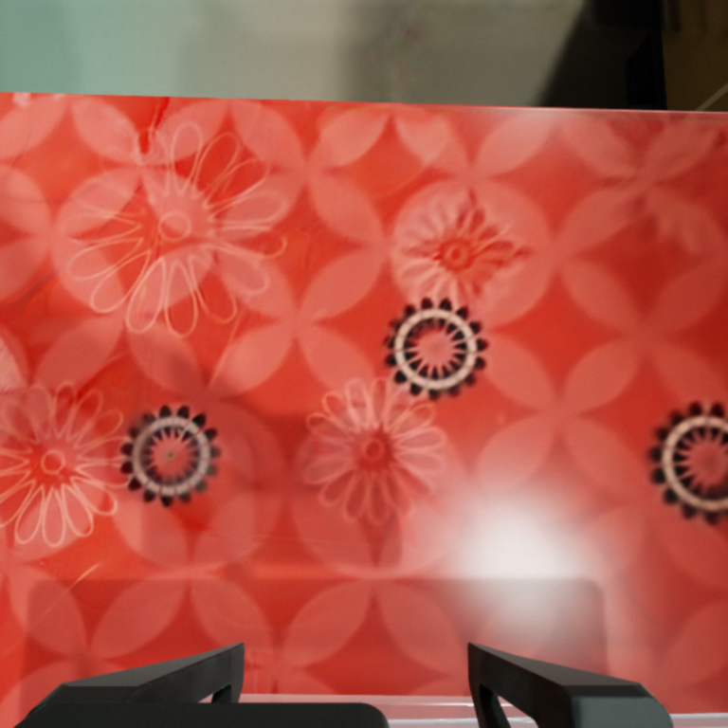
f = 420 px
- I'm trying to aim at the spot at pixel 21,272 — tell me the sideways and up/down shift. Measure in cm. Format: JSON Positive means right and up.
- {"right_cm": -18.9, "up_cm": 16.7}
- I'm trying to aim at the spot at pixel 215,348 — tell me the sideways and up/down shift. Measure in cm. Format: JSON Use signs: + is right and up.
- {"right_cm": -7.8, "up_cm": 12.4}
- I'm trying to aim at the spot at pixel 505,135 — tell me the sideways and up/down shift. Measure in cm. Format: JSON Positive means right and up.
- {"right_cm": 8.5, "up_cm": 24.9}
- would 10 cm of forward travel leave the gripper short of the spot at pixel 215,348
Format: JSON
- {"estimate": false}
